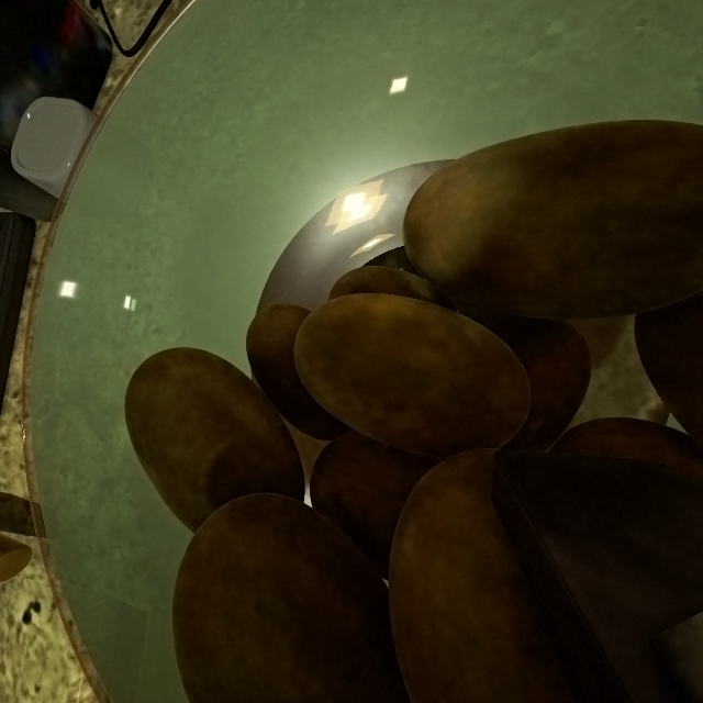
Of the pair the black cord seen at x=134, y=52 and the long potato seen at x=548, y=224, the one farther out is the black cord.
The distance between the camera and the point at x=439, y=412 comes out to 0.069 metres.
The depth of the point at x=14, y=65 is 0.205 metres.
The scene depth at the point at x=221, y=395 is 0.096 metres.
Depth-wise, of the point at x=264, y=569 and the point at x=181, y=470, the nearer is the point at x=264, y=569.
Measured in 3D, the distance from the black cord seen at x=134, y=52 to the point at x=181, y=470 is 0.380 metres.
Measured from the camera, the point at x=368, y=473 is 0.099 metres away.
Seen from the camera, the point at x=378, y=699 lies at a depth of 0.058 metres.
